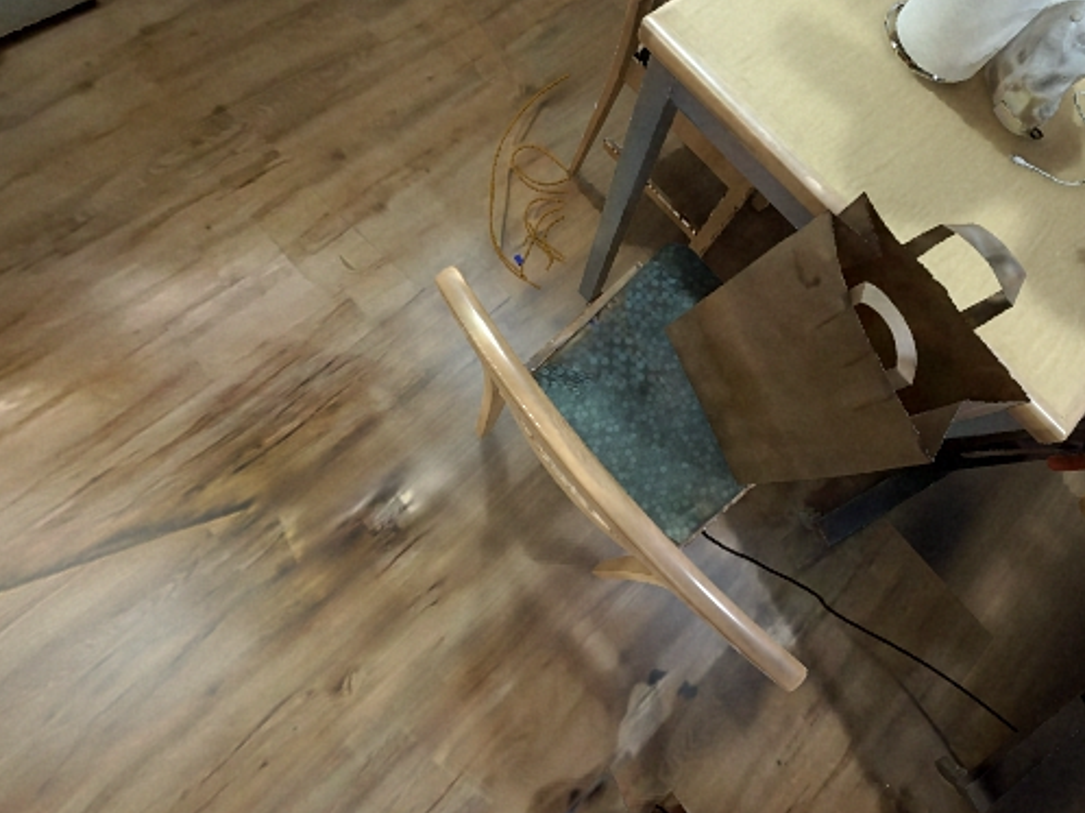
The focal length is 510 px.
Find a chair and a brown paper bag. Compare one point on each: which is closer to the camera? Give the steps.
Chair: at (626, 437), depth ≈ 86.1 cm
Brown paper bag: at (774, 358), depth ≈ 68.3 cm
Compare the depths: 68.3 < 86.1
Closer: brown paper bag
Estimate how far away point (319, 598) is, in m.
1.145
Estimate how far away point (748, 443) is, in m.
0.804
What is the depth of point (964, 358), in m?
0.606
